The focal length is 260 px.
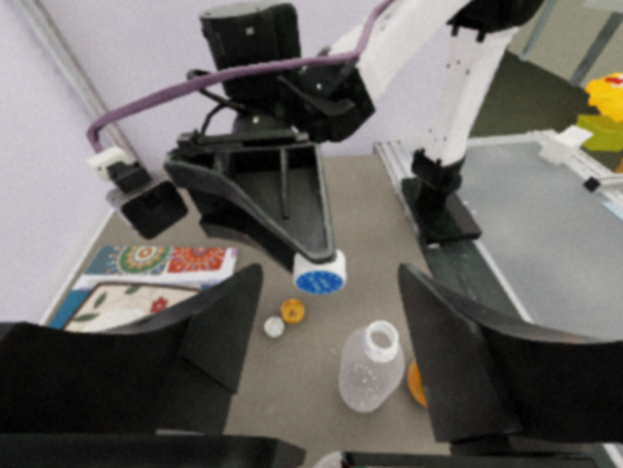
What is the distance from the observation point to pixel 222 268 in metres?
0.529

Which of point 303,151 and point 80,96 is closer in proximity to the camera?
point 303,151

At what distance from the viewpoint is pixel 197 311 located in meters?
0.087

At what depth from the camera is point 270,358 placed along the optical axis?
16.67 inches

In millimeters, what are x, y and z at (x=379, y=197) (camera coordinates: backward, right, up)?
(-642, 175, 96)

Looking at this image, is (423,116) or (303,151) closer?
(303,151)

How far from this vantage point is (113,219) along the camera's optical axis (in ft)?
2.131

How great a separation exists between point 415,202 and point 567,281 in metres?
0.309

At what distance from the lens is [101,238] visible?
2.001ft

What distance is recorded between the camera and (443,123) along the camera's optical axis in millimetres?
396

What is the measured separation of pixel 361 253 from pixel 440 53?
0.549m

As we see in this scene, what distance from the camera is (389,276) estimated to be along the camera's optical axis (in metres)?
0.499

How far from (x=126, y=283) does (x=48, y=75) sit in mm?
498

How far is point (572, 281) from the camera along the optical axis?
0.463 metres

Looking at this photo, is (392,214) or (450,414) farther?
(392,214)

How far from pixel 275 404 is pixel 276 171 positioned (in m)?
0.353

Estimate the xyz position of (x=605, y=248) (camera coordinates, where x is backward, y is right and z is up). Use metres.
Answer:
(-0.502, 0.605, -0.028)
